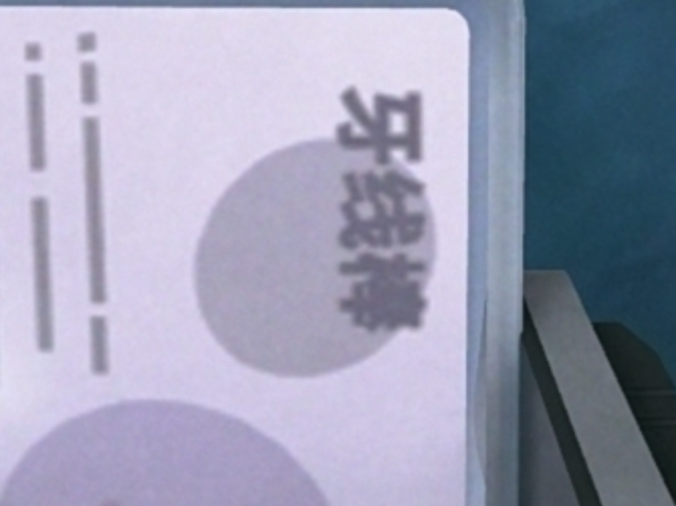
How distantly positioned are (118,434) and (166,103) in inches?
1.14

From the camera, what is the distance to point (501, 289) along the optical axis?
8.8 centimetres

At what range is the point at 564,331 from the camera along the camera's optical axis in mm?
89

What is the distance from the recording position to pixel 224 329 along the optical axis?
8.7 cm

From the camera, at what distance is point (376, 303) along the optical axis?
0.287 ft

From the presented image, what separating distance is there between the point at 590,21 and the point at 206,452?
0.503ft

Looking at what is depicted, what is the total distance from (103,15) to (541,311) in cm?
4.7

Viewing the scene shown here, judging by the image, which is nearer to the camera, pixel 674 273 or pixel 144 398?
pixel 144 398

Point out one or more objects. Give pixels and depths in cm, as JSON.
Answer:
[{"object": "small plastic case", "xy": [311, 339], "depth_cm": 8.7}]

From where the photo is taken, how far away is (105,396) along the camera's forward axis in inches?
3.40

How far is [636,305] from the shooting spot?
8.33 inches

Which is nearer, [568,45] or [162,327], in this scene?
[162,327]

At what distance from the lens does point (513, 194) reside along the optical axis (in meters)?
0.088

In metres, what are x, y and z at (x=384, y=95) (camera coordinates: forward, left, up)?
(0.088, -0.004, 0.014)

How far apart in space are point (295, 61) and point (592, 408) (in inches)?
1.49

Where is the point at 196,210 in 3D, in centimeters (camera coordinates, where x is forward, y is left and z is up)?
(8.7, 1.2, 0.4)

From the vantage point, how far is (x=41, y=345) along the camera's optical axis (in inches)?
3.39
